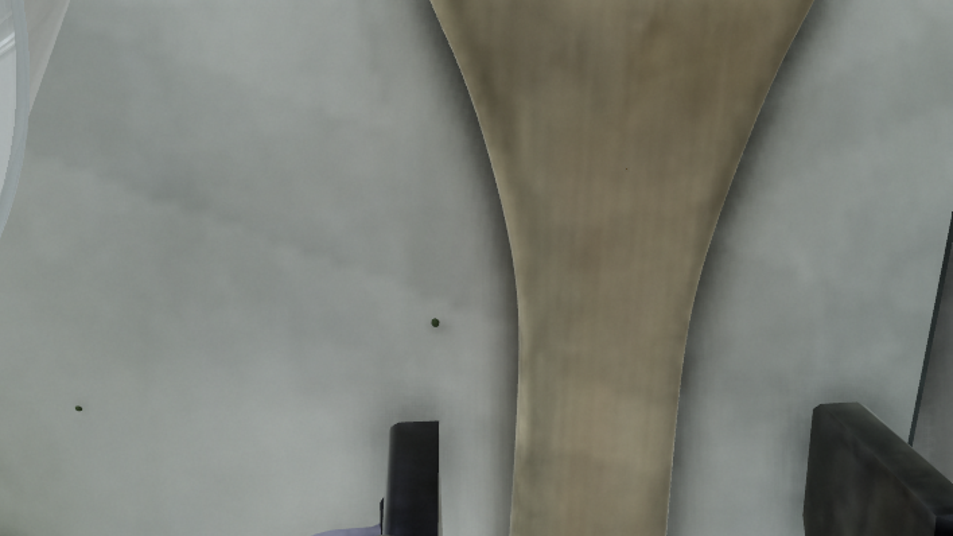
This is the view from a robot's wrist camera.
Operator: Within 3.3 cm, is the end effector aimed at the spot at (84,528)? Answer yes or no.
Robot: No.
Operator: Find the depth of the spot at (84,528). Give it in centimetres. Leave out the unit.
Robot: 17.8
